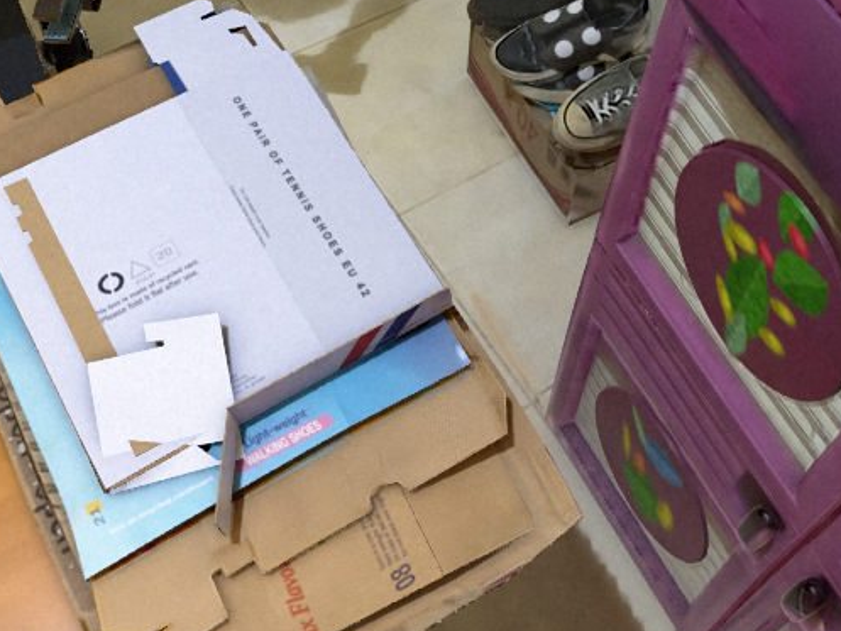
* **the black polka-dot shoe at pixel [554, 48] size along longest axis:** 26.4 centimeters
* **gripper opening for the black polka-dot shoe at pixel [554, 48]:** 9.8 centimeters
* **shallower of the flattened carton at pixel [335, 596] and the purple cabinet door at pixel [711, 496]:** The flattened carton
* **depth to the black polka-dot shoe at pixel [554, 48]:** 182.8 centimeters
